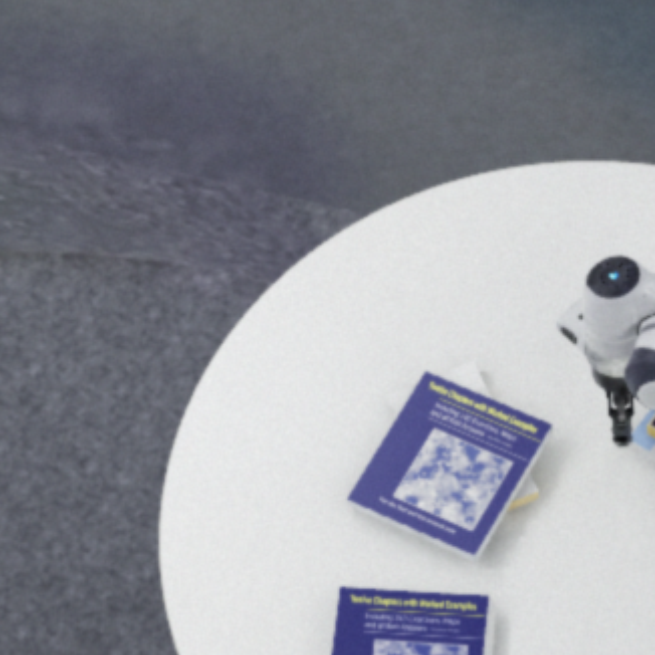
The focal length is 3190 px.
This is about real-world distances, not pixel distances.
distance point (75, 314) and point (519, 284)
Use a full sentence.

The direct distance between point (75, 314) and point (519, 284) works out to 3.8 feet.

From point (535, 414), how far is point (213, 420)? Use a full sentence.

The distance separating point (535, 414) and point (213, 420) is roughly 1.5 feet.

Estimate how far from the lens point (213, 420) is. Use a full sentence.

The depth of point (213, 420) is 14.8 feet.

